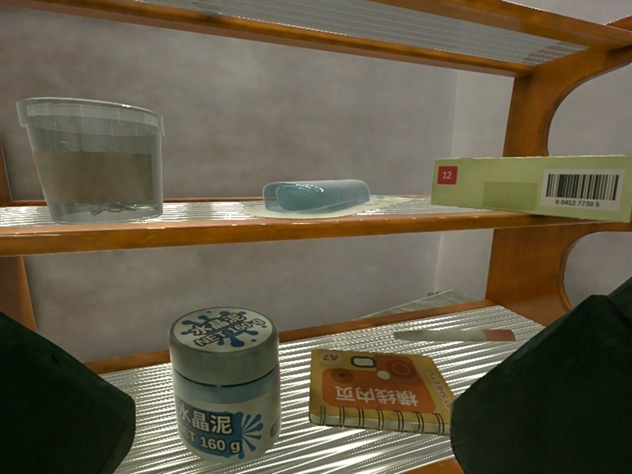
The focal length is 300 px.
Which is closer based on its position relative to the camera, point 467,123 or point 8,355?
point 8,355

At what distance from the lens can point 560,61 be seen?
29.2 cm

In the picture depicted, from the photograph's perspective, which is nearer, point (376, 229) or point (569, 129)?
point (376, 229)

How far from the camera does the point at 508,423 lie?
0.060 m

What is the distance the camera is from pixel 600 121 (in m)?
0.351

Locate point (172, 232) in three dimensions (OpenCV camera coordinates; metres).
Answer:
(-0.059, -0.002, 0.125)

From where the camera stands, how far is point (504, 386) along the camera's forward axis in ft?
0.204

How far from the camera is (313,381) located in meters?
0.220

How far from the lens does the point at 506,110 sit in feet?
1.422

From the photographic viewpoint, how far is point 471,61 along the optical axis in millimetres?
292

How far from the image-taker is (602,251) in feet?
1.159

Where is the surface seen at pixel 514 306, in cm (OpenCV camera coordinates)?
(22.9, 8.0, 35.1)

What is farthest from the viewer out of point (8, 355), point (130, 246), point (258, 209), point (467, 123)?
point (467, 123)

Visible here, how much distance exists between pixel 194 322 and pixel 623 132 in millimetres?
470

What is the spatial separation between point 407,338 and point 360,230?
18.0cm

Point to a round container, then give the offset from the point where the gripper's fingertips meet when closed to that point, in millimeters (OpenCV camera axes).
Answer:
(104, 173), offset (-87, -72, 47)

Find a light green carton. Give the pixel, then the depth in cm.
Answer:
(519,180), 18.9 cm

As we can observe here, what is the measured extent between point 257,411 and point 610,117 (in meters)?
0.467

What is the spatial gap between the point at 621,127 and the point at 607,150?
25 millimetres
